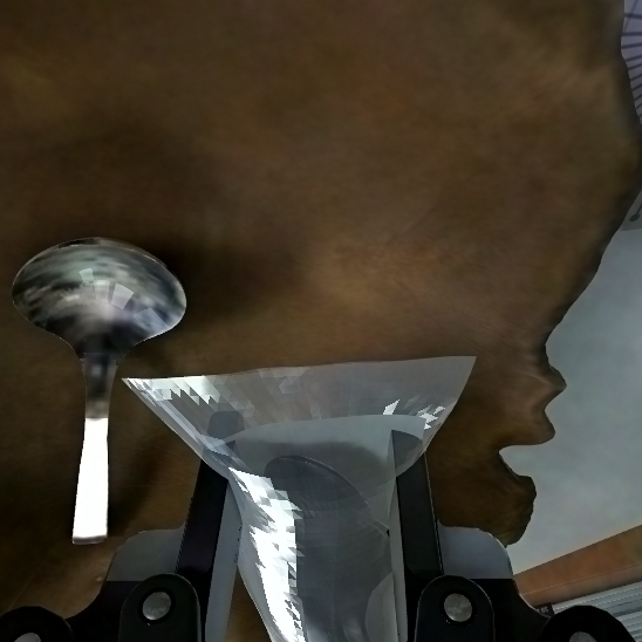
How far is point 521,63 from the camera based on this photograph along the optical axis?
0.225 ft

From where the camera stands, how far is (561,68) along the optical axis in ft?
0.228

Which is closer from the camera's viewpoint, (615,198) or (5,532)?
(615,198)

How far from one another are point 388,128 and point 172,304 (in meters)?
0.064

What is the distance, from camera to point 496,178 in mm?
87

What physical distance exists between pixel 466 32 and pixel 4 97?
60mm

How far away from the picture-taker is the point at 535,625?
0.296 ft

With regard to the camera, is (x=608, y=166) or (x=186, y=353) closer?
(x=608, y=166)

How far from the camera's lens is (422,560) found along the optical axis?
3.78 inches

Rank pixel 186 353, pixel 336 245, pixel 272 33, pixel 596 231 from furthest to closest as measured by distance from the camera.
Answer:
pixel 186 353 > pixel 336 245 > pixel 596 231 > pixel 272 33

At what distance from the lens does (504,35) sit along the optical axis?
65 millimetres

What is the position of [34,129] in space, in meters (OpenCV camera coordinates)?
(-0.041, -0.028, 0.084)

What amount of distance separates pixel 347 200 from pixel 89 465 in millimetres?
122

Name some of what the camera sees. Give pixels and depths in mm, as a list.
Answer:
- plastic packaging [333,450]: 99 mm
- silver spoon [101,284]: 123 mm

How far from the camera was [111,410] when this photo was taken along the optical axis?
0.559 ft

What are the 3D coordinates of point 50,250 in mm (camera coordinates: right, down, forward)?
(-44, -12, 95)

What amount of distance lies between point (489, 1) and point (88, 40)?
0.047m

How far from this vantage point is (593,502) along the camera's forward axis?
0.363m
